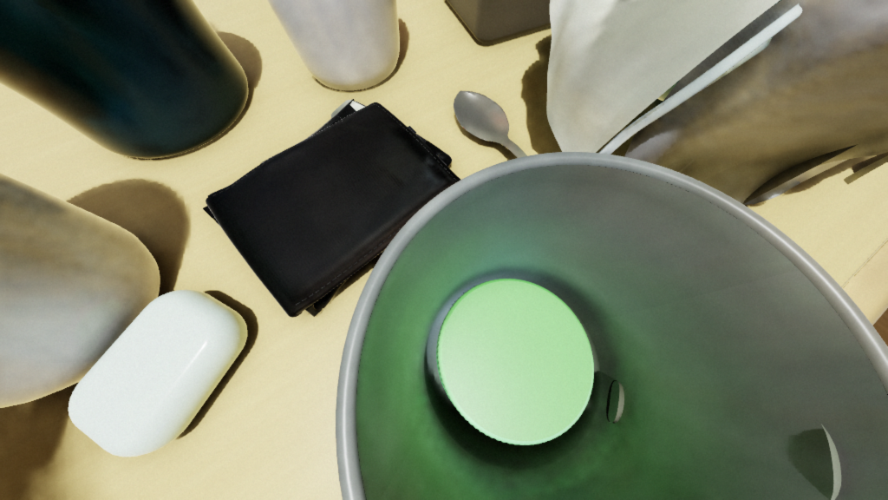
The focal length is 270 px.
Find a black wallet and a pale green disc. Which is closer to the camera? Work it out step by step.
Black wallet: at (348, 194), depth ≈ 13.6 cm
Pale green disc: at (505, 330), depth ≈ 10.4 cm
Depths: 10.4 < 13.6
Answer: pale green disc
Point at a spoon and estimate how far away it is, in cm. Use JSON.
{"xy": [493, 129], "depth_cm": 17.0}
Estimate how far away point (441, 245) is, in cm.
6.6
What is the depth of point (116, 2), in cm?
11.3
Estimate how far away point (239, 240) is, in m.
0.125
